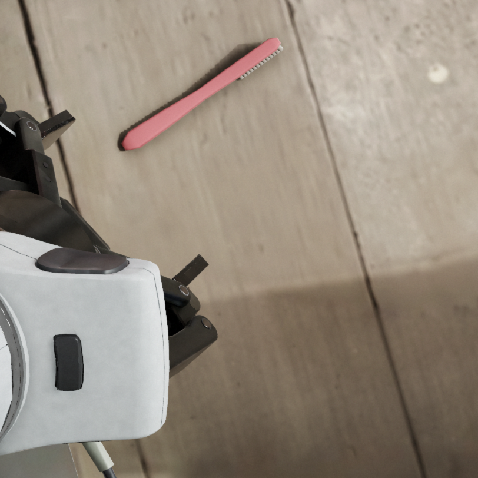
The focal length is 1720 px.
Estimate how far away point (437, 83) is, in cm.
123.1
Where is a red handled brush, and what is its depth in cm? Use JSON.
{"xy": [132, 139], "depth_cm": 119.0}
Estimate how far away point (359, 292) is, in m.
1.200
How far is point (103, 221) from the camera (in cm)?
118.7
